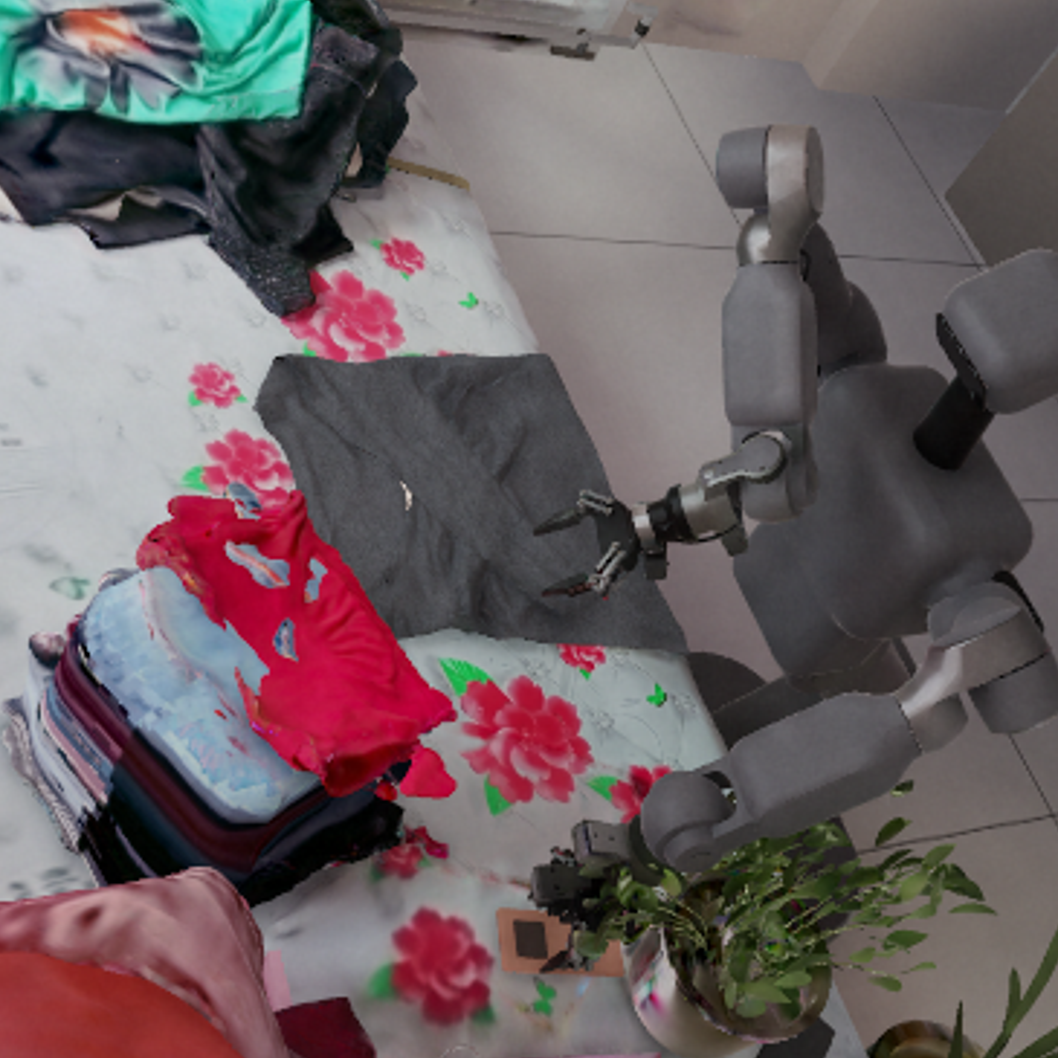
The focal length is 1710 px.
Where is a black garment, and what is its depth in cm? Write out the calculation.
Location: (265, 218)
Edge pixels: (273, 312), (292, 87)
Size in the image = √((292 − 273)² + (312 − 87)²) = 226 px
Actual size ≈ 32.8 cm
Depth = focal length × actual size / size in the image = 1710 × 32.8 / 226 = 248.2 cm
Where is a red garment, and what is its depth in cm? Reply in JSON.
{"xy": [369, 708], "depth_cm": 165.4}
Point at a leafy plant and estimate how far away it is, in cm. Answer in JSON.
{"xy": [746, 963], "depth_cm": 165.8}
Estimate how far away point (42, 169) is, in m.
2.296
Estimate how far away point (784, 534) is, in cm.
224.4
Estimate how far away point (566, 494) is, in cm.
241.0
